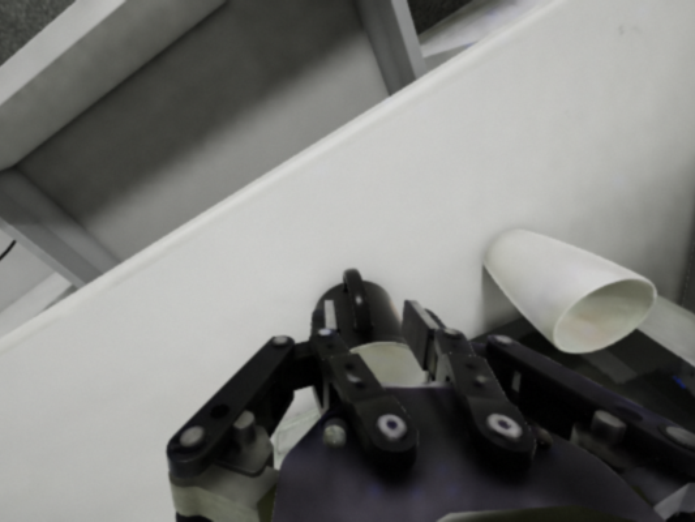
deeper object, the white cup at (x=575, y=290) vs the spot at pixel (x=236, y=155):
The spot at pixel (x=236, y=155)
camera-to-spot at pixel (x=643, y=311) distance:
22.7 centimeters
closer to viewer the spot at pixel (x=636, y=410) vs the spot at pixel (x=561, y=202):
The spot at pixel (x=636, y=410)
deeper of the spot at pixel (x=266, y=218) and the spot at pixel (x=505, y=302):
The spot at pixel (x=505, y=302)
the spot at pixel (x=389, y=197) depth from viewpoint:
25.2 centimeters
